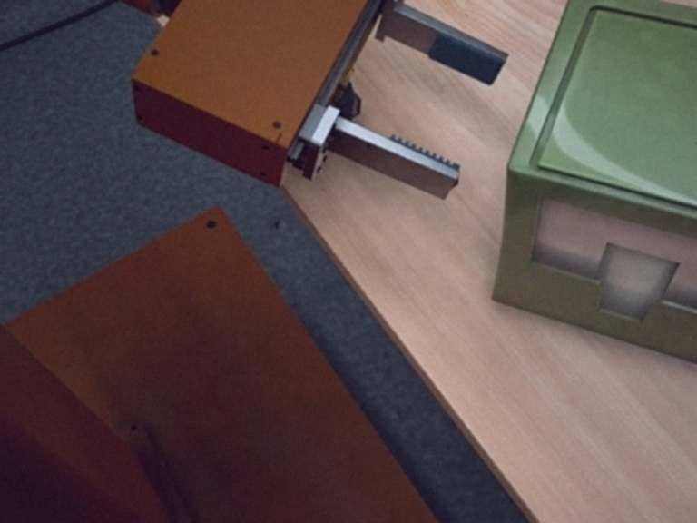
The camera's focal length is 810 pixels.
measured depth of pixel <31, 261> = 126cm.
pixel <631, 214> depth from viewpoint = 35cm.
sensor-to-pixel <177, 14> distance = 43cm.
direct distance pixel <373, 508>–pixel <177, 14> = 51cm.
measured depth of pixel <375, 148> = 43cm.
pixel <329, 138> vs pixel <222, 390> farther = Pixel <222, 390>.
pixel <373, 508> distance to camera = 76cm.
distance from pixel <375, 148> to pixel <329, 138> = 3cm.
